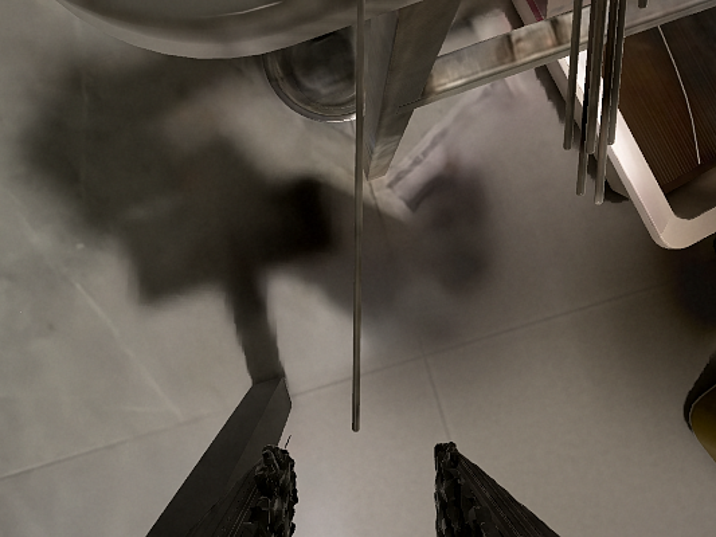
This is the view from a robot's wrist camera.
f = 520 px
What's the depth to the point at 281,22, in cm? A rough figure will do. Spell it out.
Thirteen centimetres.
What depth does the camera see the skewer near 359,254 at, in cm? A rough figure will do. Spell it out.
Thirteen centimetres.
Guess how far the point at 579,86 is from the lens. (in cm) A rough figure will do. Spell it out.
Fifty-two centimetres.
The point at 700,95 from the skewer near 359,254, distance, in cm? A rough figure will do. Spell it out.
Sixty-two centimetres.
